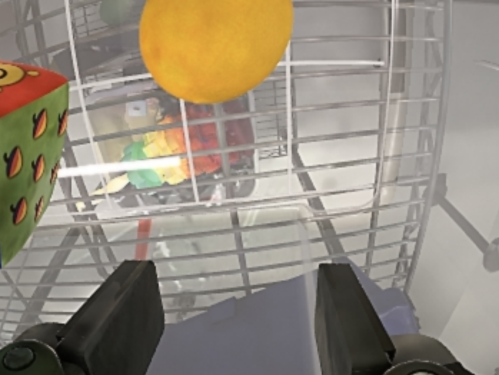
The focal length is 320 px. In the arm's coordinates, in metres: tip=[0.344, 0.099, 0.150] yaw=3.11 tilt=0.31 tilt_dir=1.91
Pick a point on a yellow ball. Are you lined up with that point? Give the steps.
Yellow ball: pixel (222, 3)
Going straight down, the gripper lands at: (231, 138)
Error right in the picture ≈ -0.001 m
Error up in the picture ≈ 0.069 m
Picture right, in the arm's axes = (cos(yaw), sin(yaw)) = (cos(3.11), sin(3.11)) = (-1.000, 0.032)
Picture up, in the arm's axes = (-sin(yaw), cos(yaw)) = (-0.032, -1.000)
Move = error right × picture right + error up × picture up = -0.001 × (-1.000, 0.032) + 0.069 × (-0.032, -1.000) = (-0.001, -0.069) m
Target = tip + move = (0.344, 0.099) + (-0.001, -0.069) = (0.343, 0.030) m
Distance to move = √((-0.001)² + (-0.069)²) = 0.069 m
Lined up (within 0.02 m)? 0.069 ≥ 0.02, so no
